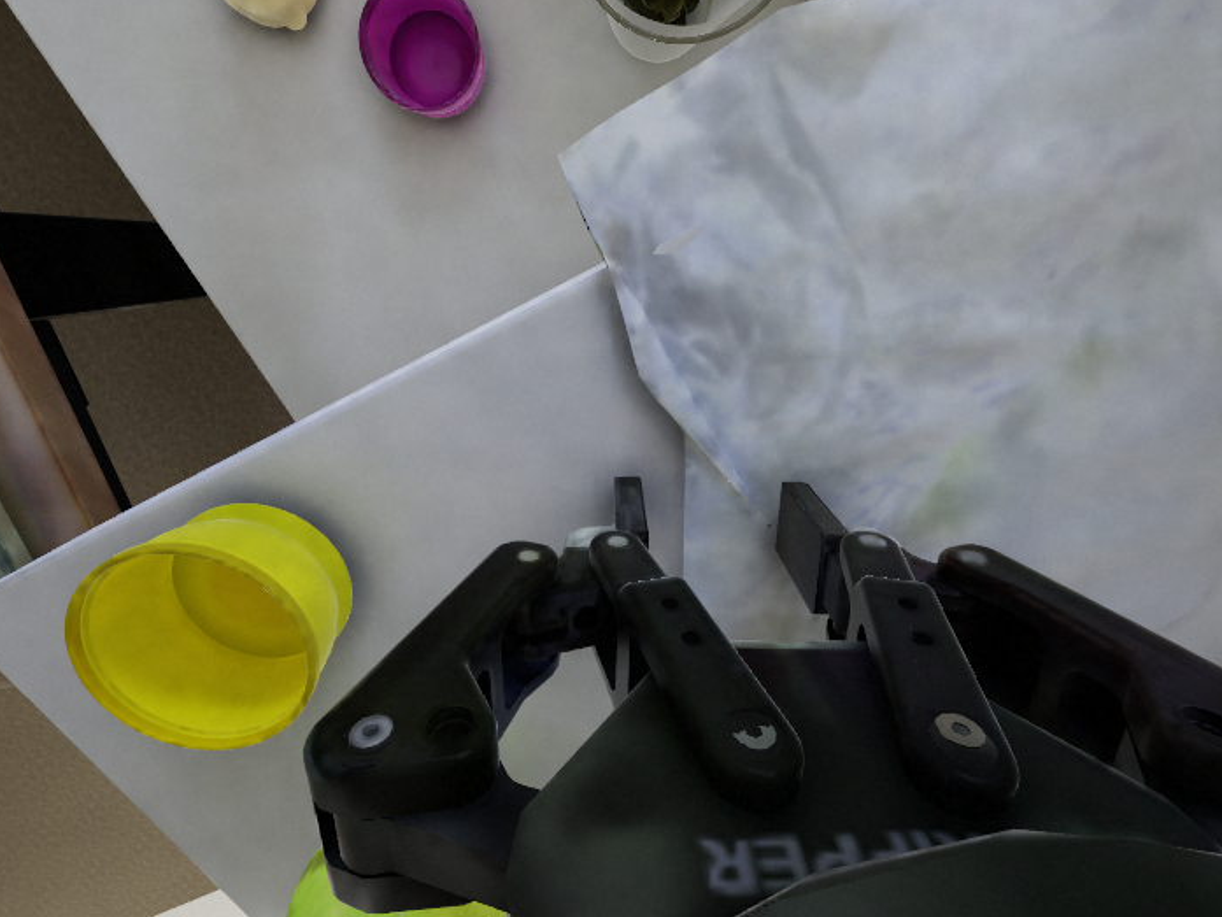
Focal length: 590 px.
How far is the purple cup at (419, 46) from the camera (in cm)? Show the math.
Real size ≈ 5.9 cm
Edge pixels: (363, 61), (478, 32)
Size in pixels = √((478 − 363)² + (61 − 32)²) = 119 px
Distance from the camera = focal length × real size / size in pixels = 590 × 5.9 / 119 = 29.3 cm
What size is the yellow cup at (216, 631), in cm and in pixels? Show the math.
Real size ≈ 5.8 cm
Edge pixels: (168, 531), (268, 739)
Size in pixels = √((268 − 168)² + (739 − 531)²) = 231 px
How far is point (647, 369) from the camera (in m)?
0.153
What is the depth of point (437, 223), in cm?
34.7
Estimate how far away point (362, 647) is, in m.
0.187
